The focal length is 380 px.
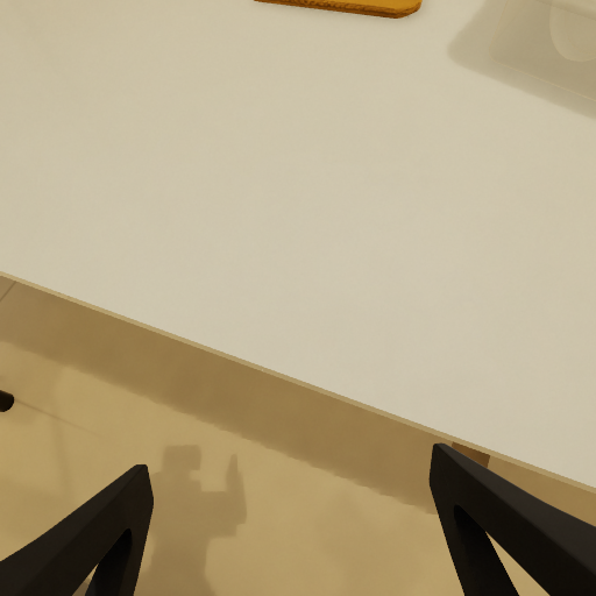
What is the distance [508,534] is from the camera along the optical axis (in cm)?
7.0

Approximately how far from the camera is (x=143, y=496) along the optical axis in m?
0.099

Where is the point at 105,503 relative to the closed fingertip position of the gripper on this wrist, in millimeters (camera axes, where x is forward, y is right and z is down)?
(-24, -38, -5)

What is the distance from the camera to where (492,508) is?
74 mm

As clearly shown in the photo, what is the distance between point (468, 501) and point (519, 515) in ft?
0.060

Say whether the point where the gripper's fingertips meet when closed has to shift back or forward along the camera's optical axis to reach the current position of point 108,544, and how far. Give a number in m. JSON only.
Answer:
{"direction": "back", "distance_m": 0.025}

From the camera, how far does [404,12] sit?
297 millimetres

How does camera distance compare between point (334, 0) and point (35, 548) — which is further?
point (334, 0)

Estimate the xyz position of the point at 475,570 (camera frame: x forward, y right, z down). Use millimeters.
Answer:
(83, 38, 59)

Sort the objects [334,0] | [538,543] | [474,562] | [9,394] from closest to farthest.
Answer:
[538,543], [474,562], [334,0], [9,394]

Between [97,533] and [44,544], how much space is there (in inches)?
0.41

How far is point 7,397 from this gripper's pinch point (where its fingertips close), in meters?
1.103

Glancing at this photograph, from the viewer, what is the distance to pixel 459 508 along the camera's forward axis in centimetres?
9.1

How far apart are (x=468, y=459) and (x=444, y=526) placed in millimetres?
21

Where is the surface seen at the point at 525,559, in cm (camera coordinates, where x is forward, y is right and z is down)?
(6.6, 3.9, 4.5)

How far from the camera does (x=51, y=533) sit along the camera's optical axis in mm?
70

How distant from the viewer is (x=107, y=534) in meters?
0.079

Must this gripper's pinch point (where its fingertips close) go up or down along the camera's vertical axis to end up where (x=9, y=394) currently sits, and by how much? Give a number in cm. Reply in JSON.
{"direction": "down", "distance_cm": 18.9}

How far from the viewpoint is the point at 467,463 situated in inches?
3.45

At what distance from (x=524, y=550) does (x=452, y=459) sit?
26mm

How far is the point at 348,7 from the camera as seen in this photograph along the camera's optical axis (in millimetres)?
302

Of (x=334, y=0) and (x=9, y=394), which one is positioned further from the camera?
(x=9, y=394)

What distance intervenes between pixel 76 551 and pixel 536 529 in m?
0.079

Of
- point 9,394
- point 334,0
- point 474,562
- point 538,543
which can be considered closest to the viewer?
point 538,543

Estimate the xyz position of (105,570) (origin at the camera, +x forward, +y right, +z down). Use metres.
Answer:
(0.086, -0.043, 0.061)
